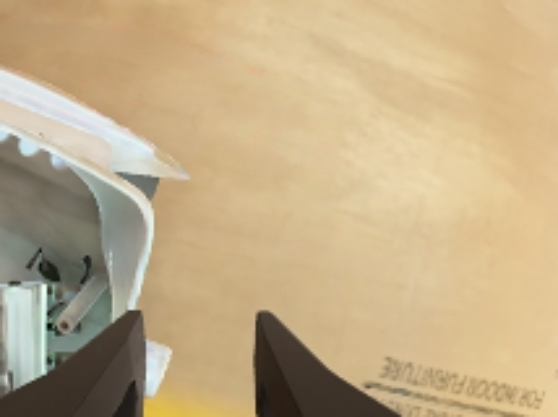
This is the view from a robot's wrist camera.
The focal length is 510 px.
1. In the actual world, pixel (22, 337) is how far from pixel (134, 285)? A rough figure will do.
It comes to 8 centimeters.
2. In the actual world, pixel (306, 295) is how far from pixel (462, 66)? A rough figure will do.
It comes to 19 centimeters.
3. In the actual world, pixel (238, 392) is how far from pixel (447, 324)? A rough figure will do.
It comes to 13 centimeters.
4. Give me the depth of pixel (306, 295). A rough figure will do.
The depth is 28 centimeters.
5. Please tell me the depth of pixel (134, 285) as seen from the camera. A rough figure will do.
Maybe 15 centimeters.
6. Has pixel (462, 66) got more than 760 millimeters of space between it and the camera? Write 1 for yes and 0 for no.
0
